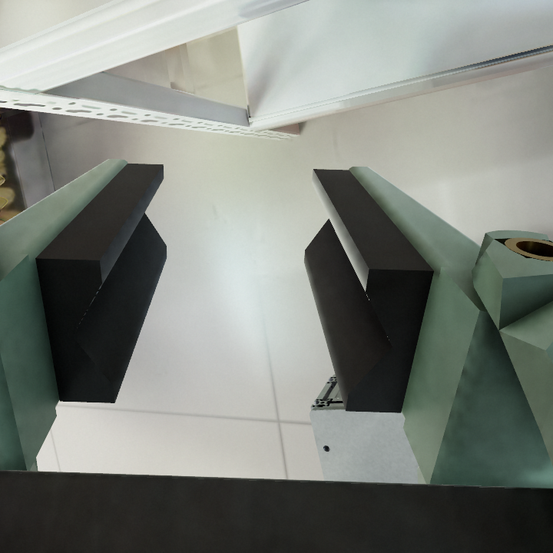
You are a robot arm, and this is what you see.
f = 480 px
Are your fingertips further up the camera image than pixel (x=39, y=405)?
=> yes
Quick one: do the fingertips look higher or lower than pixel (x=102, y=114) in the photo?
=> lower
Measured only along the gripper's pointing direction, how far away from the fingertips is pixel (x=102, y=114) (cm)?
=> approximately 42.0 centimeters
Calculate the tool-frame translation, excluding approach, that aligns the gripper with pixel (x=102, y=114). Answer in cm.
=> left 14.5 centimeters; down 3.2 centimeters
